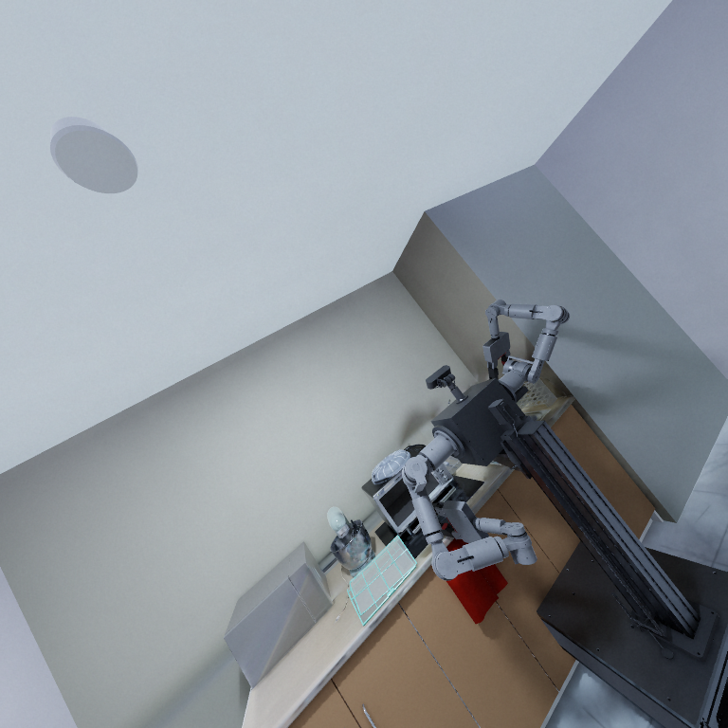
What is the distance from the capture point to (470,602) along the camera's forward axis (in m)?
1.11

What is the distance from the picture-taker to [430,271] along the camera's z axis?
79.20 inches

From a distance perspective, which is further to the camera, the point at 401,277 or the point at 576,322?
the point at 401,277

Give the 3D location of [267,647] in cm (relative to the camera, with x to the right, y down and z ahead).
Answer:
(-44.4, 130.9, 117.4)

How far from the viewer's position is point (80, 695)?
121.8 centimetres

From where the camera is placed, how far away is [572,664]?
1.20 m

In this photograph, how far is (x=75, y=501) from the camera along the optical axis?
1412 mm

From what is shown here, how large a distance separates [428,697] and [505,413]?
1.20m

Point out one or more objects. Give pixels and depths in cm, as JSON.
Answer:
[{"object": "teal gridded panel", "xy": [367, 590], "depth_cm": 113.3}, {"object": "grey lid", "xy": [393, 464], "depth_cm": 152.0}, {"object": "cupboard door", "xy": [402, 666], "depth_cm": 104.3}, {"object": "grey box", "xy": [247, 632], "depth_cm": 117.2}]

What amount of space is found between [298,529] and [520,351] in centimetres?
188.4

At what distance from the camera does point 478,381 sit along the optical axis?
2.25m

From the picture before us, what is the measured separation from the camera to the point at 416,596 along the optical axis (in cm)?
112.7

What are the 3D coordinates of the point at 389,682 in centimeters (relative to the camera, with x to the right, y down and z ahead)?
(10.1, 127.3, 101.8)

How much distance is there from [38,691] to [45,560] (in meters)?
0.52

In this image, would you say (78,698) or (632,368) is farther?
(632,368)

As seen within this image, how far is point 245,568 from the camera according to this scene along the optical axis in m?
1.50

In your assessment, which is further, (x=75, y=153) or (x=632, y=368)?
(x=632, y=368)

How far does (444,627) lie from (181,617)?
1.38 metres
